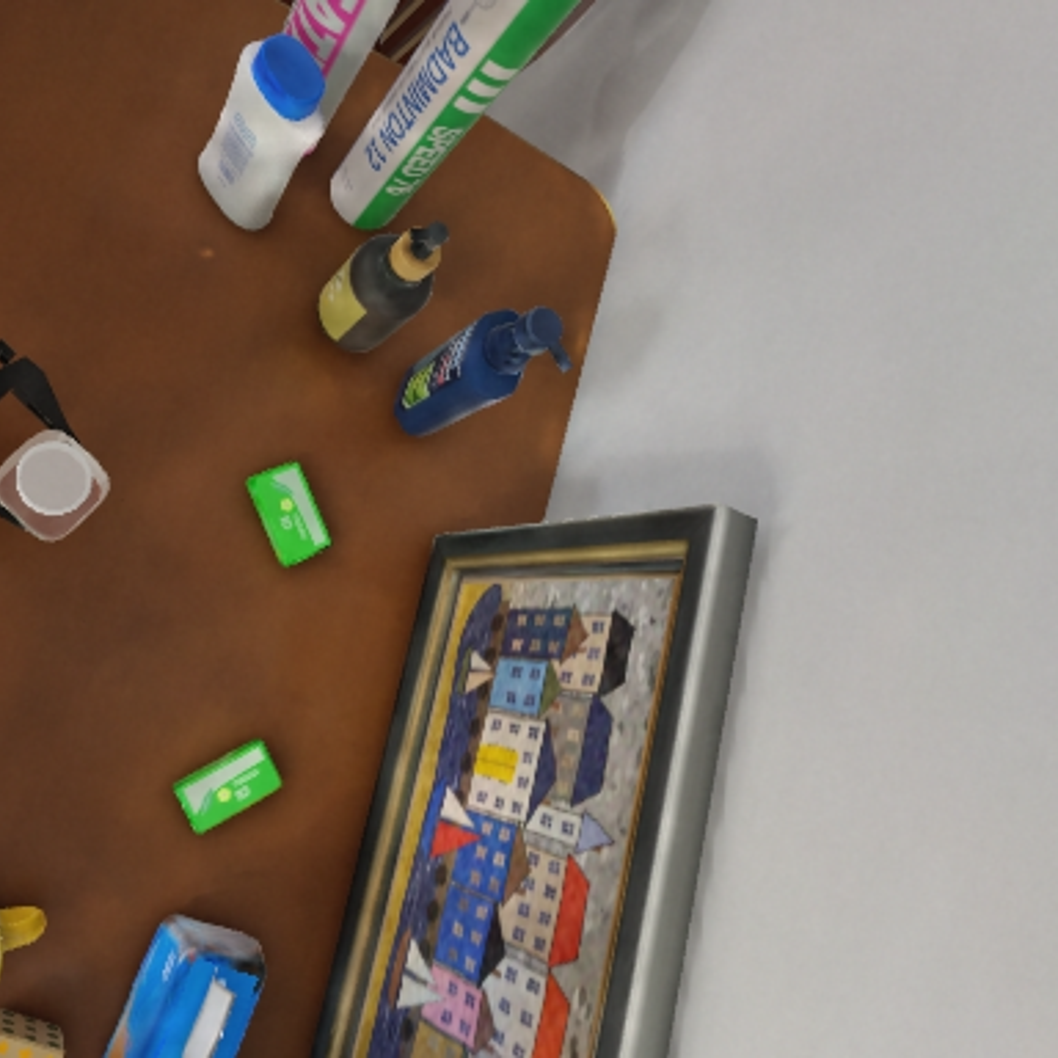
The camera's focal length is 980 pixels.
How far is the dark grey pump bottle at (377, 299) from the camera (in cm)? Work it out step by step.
True size ~ 7.3 cm
Edge pixels: (343, 264), (403, 325)
Apparent size = sqrt((403 - 343)**2 + (325 - 264)**2) = 86 px
Depth = focal length * true size / apparent size = 980 * 7.3 / 86 = 83.2 cm
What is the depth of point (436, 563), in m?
0.918
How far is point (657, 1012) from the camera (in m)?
0.578
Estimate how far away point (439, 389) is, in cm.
83.9
